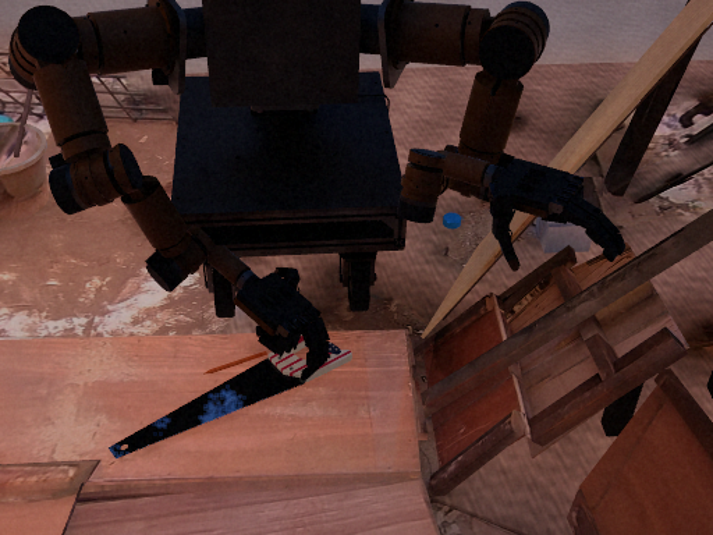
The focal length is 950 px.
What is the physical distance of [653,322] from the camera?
1878mm

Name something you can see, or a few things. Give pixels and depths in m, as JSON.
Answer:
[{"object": "hand saw", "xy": [240, 394], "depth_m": 2.058}, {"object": "light tan wooden board", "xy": [585, 137], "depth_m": 2.059}]

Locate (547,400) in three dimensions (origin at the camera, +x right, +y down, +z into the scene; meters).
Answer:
(0.402, 0.279, 2.000)

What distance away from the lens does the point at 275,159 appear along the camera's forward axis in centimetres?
228.5

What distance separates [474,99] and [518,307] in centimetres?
48.8

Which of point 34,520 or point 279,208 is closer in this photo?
point 34,520

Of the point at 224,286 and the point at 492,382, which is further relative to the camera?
the point at 224,286

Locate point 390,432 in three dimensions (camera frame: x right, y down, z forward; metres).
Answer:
(0.072, 0.347, 2.003)

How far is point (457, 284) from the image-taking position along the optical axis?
2457mm

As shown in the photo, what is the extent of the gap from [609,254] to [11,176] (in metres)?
1.68

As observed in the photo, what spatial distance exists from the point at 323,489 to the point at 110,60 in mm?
994

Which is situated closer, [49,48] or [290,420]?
[49,48]

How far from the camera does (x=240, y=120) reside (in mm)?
2409

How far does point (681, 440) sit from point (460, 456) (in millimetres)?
463

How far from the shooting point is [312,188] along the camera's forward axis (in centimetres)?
220.1

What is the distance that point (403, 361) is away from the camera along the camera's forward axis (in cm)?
215.5

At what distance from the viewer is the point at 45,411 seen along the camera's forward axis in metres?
2.03

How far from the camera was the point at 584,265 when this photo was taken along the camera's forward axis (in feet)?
6.88
